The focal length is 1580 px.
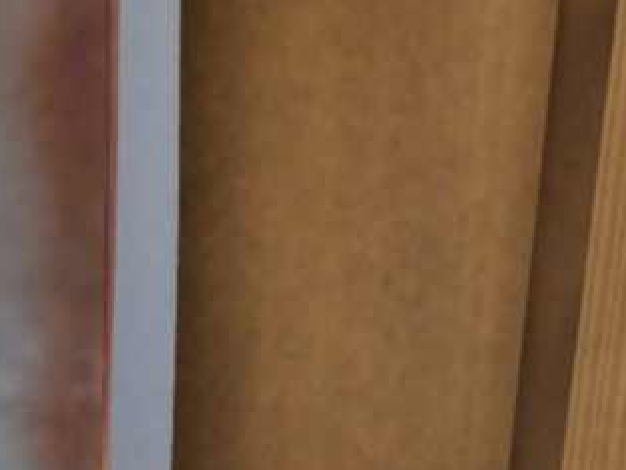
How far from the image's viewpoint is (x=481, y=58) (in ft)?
0.451

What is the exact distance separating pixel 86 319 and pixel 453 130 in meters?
0.047

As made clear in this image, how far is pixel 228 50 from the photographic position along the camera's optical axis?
13.5 centimetres

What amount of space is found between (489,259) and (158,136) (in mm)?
32

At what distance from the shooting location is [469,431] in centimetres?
14.7

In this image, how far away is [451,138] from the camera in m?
0.139

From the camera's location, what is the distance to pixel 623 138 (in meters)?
0.123

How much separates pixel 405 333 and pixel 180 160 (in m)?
0.026

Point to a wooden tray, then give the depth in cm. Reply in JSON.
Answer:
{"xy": [587, 445], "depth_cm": 13.0}

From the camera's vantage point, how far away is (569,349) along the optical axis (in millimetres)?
130

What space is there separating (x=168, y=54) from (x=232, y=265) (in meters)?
0.021

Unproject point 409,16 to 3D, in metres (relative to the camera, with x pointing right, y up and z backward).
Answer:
(0.008, 0.018, -0.136)

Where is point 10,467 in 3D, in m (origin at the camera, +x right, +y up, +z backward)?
(-0.020, -0.016, -0.105)

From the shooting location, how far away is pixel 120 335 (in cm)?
13.6

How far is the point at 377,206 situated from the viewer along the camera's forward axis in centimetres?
14.0
